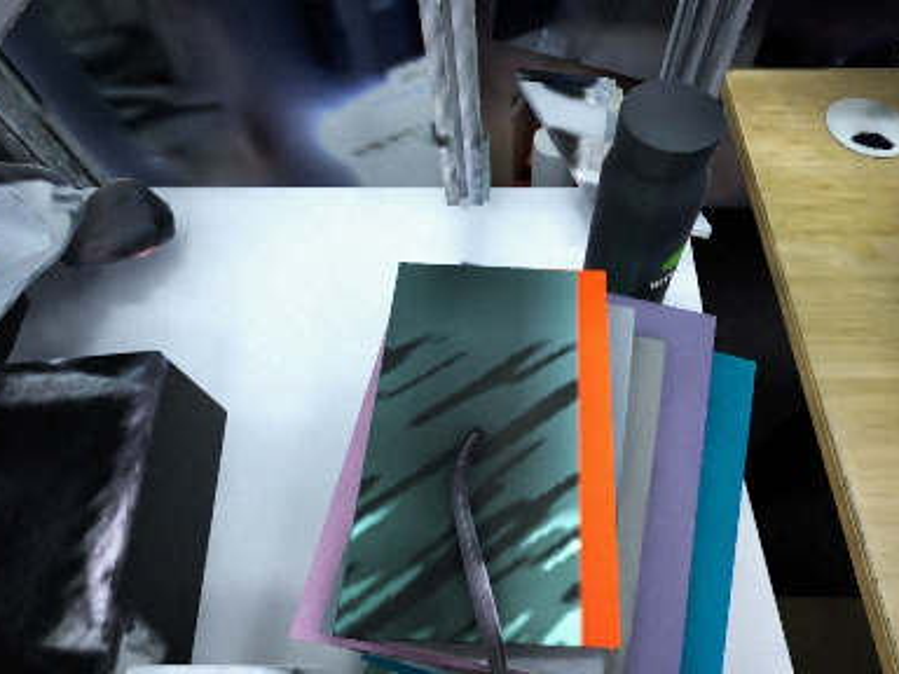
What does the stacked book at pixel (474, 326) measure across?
approximately 14.0 centimetres
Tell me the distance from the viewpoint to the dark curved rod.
approximately 29.6 centimetres
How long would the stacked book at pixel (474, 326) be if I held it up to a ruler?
approximately 22.1 centimetres
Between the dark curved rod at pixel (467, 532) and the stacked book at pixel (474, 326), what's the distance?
approximately 12.8 centimetres
